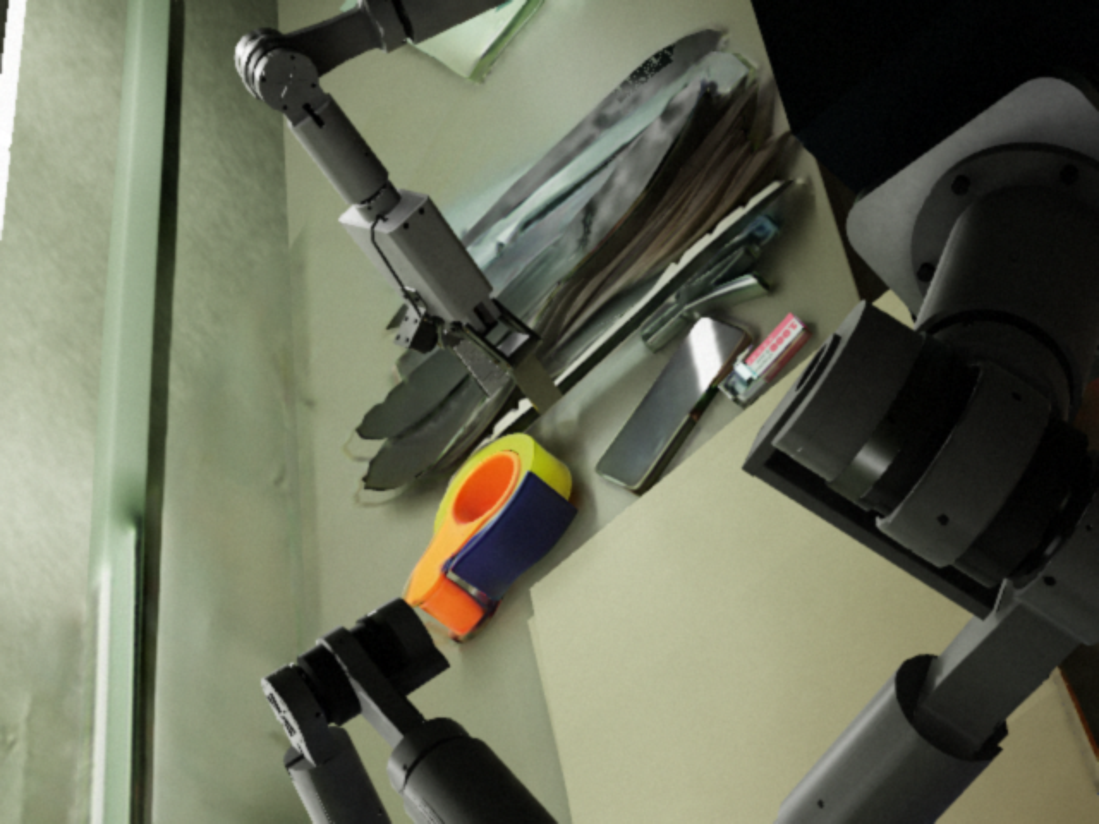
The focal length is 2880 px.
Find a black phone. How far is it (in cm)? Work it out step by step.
Position in the image: (663, 438)
Opposite edges: (616, 485), (731, 324)
Size in pixels = sqrt((731 - 616)^2 + (485 - 324)^2) = 198 px
Actual size ≈ 16.3 cm
Distance = focal length * actual size / size in pixels = 2880 * 16.3 / 198 = 237.1 cm
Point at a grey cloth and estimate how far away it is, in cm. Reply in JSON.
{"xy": [596, 225], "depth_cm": 250.8}
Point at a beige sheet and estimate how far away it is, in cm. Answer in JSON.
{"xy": [692, 460], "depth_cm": 228.7}
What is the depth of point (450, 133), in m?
2.973
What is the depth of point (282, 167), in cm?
344.7
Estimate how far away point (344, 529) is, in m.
2.658
